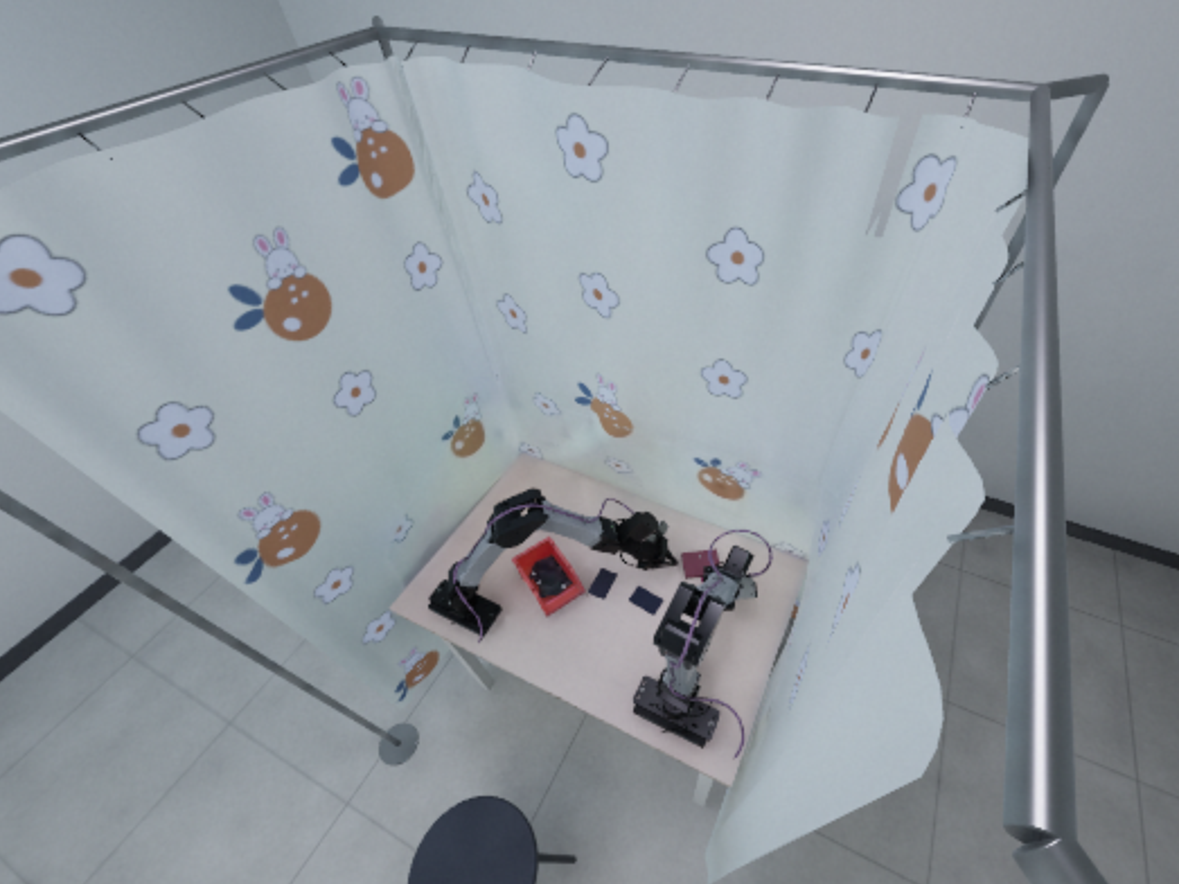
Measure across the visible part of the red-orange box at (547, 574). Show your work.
Real span ≈ 19.4 cm
Endpoints: (529, 546), (567, 604)
Span in the image = √((567 - 529)² + (604 - 546)²) = 69 px
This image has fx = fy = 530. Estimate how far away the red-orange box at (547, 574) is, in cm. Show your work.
Distance = focal length × real span / span in the image = 530 × 19.4 / 69 = 149.0 cm
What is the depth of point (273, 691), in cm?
204.5
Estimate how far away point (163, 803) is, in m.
1.810
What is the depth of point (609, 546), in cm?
131.0
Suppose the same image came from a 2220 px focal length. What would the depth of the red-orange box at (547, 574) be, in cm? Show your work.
Distance = focal length × real span / span in the image = 2220 × 19.4 / 69 = 624.2 cm
